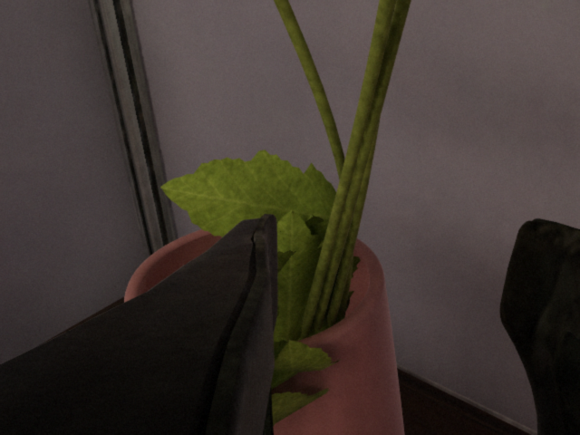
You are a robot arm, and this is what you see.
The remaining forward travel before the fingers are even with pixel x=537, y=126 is 0.320 metres.
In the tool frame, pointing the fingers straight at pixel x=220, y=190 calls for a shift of 0.032 metres to the left and 0.036 metres down.
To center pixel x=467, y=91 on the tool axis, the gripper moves 0.104 metres to the right and 0.113 metres down.
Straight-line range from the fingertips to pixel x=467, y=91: 0.387 metres.
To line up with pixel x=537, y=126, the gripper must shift right.
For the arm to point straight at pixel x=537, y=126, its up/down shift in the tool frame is 0.122 metres down.
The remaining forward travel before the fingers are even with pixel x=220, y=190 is 0.084 metres.
